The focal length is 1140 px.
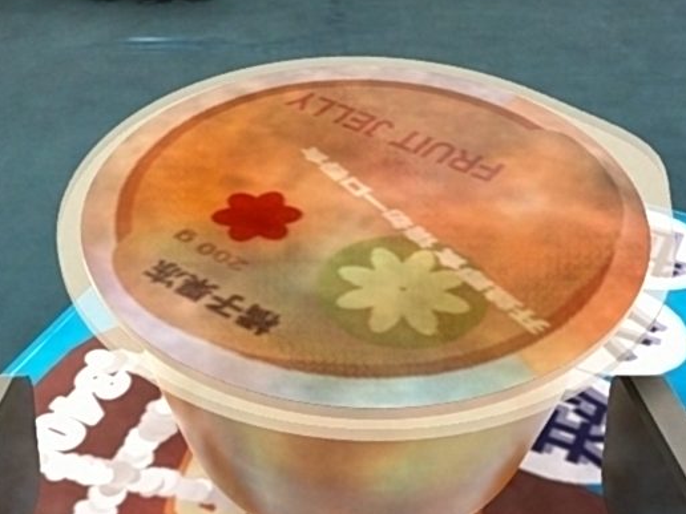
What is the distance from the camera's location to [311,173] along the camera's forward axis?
179 millimetres

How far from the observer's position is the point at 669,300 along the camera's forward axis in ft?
0.793

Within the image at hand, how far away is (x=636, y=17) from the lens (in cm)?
45.3

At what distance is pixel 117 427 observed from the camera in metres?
0.211

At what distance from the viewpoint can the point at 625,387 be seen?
0.163 metres

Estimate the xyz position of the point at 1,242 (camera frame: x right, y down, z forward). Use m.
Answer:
(-0.100, -0.004, 0.333)

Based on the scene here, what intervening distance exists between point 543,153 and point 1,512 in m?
0.098

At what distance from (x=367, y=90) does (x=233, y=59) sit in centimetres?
23.1

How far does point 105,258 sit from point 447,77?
0.074 m

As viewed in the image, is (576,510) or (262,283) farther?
(576,510)

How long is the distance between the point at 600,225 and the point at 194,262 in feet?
0.196

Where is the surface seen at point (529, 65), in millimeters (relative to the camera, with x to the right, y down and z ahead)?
(69, -71, 421)

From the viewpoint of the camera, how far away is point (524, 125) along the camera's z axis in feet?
0.628

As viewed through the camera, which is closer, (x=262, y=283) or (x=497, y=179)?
(x=262, y=283)

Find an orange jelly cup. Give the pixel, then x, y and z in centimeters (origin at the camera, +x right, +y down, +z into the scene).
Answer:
[422, 339], at (1.0, 1.1, 15.0)

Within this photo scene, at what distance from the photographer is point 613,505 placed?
0.170 meters

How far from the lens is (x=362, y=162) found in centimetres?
18.2
